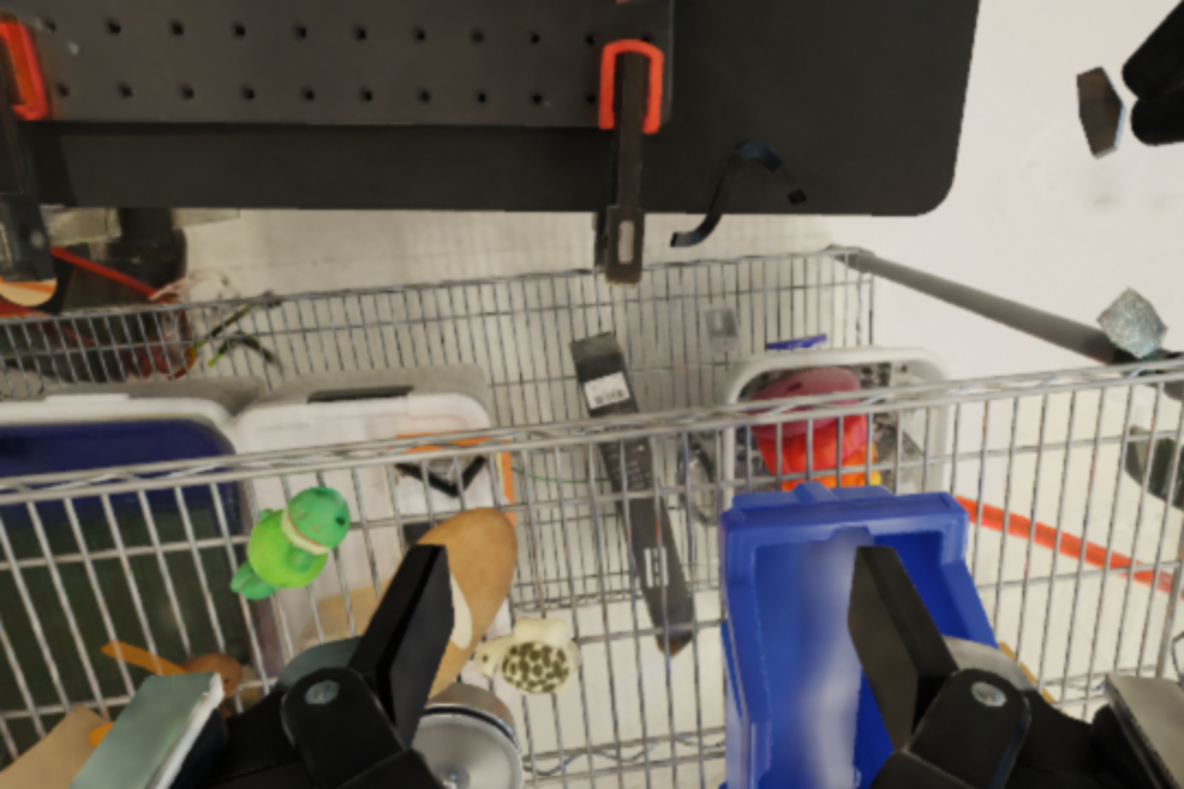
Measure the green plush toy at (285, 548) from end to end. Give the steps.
True size: about 7.7 cm
Edge pixels: (252, 598), (328, 487)
Size in the image = sqrt((328 - 252)^2 + (598 - 487)^2) = 135 px
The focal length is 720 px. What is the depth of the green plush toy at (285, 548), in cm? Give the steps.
Distance from the camera = focal length * true size / size in the image = 720 * 7.7 / 135 = 41.1 cm
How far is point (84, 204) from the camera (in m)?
0.339
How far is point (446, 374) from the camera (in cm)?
94.0
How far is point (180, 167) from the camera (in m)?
0.339
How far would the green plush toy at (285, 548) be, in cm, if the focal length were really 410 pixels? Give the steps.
Distance from the camera = focal length * true size / size in the image = 410 * 7.7 / 135 = 23.4 cm
